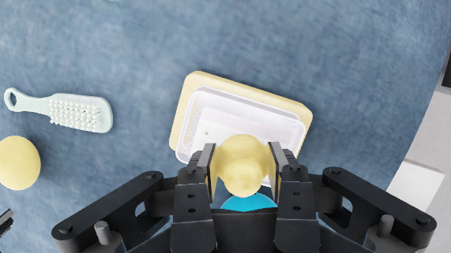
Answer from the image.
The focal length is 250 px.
**Question:** What's the vertical misalignment between the gripper heading and the yellow ball at (20, 161), seen in the wrist cam (inches)?
**Answer:** Should be 1.4 inches down.

**Question:** Test item: indicate whether the yellow ball at (20, 161) is located left or right of the gripper.
**Answer:** left

